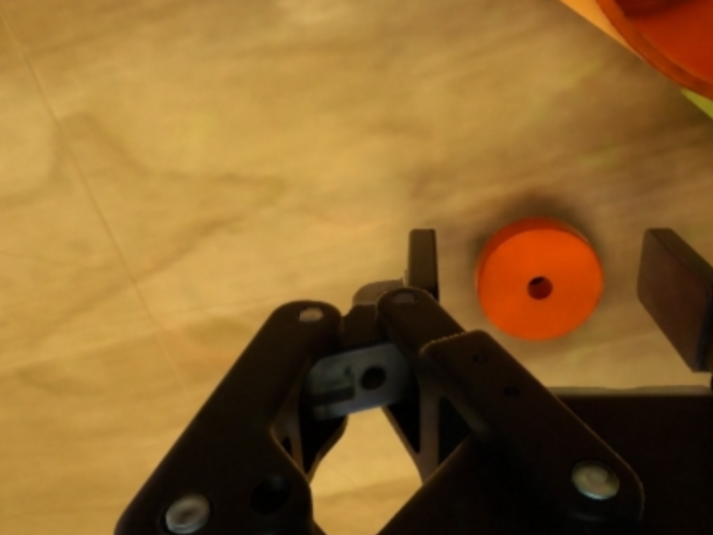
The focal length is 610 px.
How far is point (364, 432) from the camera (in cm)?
20.6
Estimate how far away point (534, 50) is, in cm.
16.3
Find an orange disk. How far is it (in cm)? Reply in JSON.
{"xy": [582, 275], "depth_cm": 17.5}
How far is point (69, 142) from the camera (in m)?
0.17
